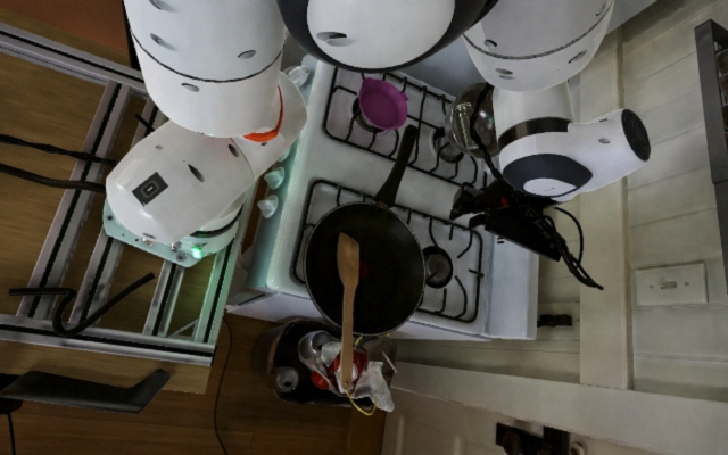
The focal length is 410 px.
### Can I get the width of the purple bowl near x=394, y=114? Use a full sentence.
From the image, the width of the purple bowl near x=394, y=114 is estimated at 12.0 cm.

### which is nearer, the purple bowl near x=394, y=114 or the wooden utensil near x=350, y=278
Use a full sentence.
Of the purple bowl near x=394, y=114 and the wooden utensil near x=350, y=278, the shallower in depth is the wooden utensil.

